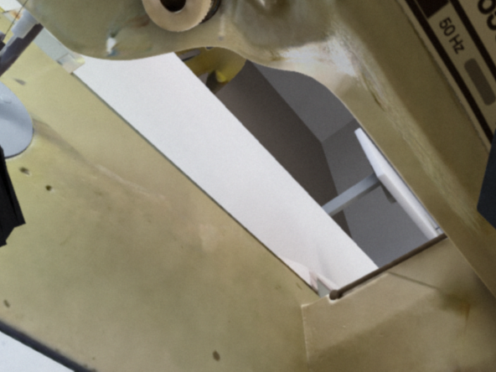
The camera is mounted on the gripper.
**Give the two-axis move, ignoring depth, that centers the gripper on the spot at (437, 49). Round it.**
Lining up the fingers on the spot at (437, 49) means moving them 6 cm to the right and 2 cm up.

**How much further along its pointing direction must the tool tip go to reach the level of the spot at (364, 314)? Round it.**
Along where the gripper points, the separation between its tips and the spot at (364, 314) is 15 cm.

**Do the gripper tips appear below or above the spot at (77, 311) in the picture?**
The gripper tips appear above the spot at (77, 311) in the picture.

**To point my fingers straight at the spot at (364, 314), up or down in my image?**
Judging by the wrist camera, the tool tip reaches alignment with the spot at (364, 314) by moving down.

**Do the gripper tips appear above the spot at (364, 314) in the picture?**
Yes.

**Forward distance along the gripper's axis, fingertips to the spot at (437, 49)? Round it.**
Looking down the gripper's axis, the fingertips are behind the spot at (437, 49) by 7 cm.

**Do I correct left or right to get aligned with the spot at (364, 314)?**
To line up with the spot at (364, 314), the gripper must shift right.

